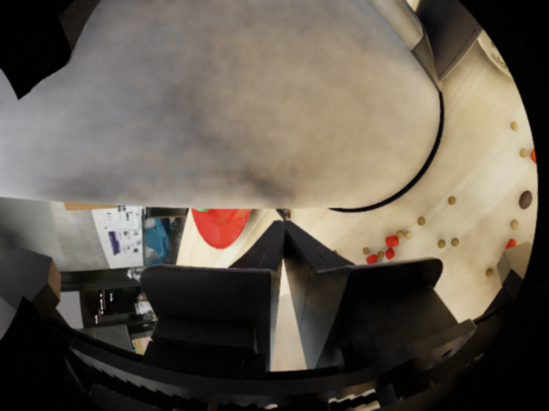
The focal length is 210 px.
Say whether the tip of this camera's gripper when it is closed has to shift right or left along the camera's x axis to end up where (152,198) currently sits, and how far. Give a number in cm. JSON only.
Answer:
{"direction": "left", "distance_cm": 3.9}

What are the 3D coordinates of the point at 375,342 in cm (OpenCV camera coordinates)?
(1.9, 2.6, 3.1)

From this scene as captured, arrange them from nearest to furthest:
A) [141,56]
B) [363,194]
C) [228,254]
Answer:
[141,56]
[363,194]
[228,254]

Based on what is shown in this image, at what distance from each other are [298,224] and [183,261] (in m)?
0.51

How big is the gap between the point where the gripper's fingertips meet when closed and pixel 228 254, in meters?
0.23

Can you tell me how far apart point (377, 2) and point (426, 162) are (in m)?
0.10

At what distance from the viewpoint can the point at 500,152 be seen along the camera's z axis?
0.07 meters

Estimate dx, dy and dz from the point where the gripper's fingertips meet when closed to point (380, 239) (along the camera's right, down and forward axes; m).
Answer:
(0.071, 0.011, 0.022)

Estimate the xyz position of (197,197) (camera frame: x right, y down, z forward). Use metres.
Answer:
(-0.023, -0.002, 0.061)

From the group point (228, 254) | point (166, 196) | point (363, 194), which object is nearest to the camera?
point (166, 196)

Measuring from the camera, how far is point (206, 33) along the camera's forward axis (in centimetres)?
2.6

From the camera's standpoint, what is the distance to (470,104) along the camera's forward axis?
7.7 cm

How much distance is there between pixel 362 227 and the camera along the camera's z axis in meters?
0.15

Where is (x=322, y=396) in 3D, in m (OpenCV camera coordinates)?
(0.009, 0.035, 0.027)

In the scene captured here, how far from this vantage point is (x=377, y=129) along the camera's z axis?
0.202 feet

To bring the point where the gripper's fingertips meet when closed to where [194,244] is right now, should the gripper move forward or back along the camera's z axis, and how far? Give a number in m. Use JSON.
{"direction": "forward", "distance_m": 0.354}

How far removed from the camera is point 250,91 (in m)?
0.04

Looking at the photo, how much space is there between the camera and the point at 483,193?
0.08 m

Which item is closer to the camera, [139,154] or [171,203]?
[139,154]

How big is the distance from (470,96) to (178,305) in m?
0.17

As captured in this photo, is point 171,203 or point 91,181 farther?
point 171,203

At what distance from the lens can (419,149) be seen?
0.293ft

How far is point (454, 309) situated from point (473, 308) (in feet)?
0.04

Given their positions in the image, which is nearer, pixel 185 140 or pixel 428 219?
pixel 185 140

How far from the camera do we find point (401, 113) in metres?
0.06

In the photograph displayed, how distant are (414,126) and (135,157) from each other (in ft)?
0.33

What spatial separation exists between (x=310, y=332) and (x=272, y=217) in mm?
171
